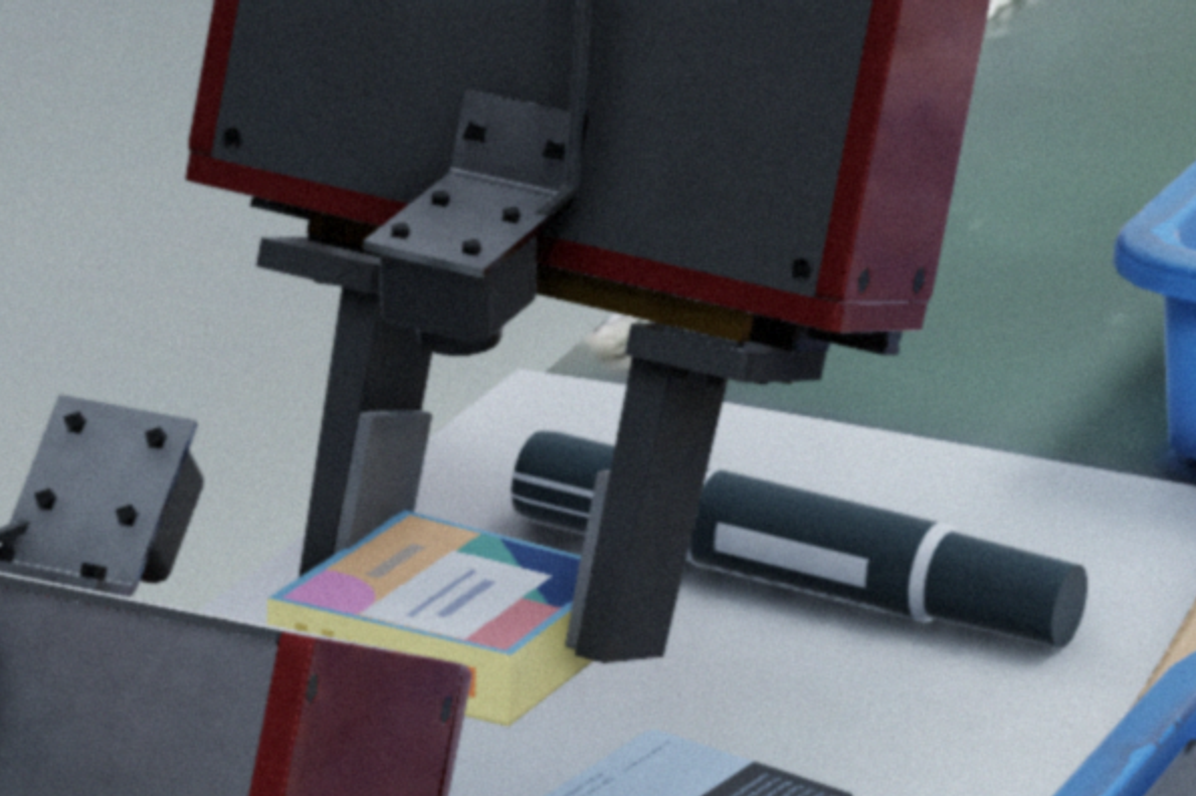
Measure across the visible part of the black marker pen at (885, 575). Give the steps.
Actual size ≈ 2.3 cm
Edge pixels: (877, 610), (902, 512)
Size in the image = √((902 - 877)² + (610 - 512)²) = 101 px
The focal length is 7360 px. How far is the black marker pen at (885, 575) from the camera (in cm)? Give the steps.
Depth = focal length × actual size / size in the image = 7360 × 2.3 / 101 = 167.6 cm
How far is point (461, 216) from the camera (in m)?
1.451
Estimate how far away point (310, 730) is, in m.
1.228
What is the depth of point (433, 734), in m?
1.285
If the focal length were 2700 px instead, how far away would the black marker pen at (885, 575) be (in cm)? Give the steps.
Depth = focal length × actual size / size in the image = 2700 × 2.3 / 101 = 61.5 cm
